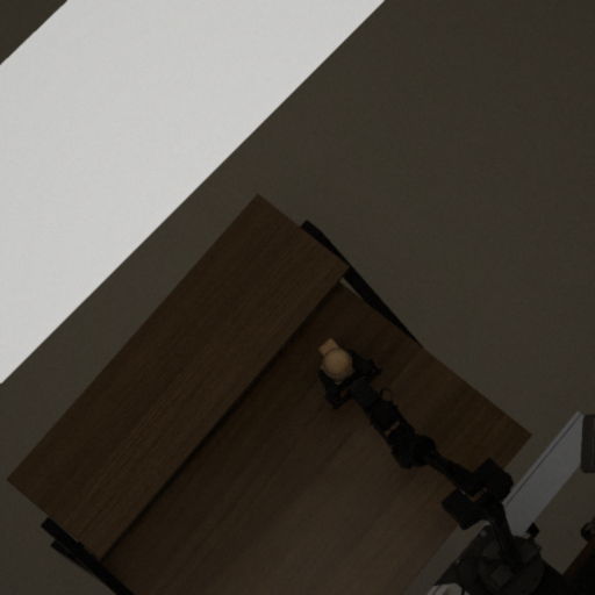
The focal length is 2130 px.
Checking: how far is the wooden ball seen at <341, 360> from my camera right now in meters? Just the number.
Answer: 3.43
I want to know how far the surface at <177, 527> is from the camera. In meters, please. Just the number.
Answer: 3.55
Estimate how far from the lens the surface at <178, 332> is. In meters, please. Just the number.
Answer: 3.50
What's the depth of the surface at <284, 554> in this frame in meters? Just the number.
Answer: 3.53
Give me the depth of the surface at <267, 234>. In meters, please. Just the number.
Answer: 3.54
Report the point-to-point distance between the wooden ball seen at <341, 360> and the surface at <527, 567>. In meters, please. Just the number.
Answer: 0.45
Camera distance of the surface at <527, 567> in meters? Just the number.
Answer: 3.44
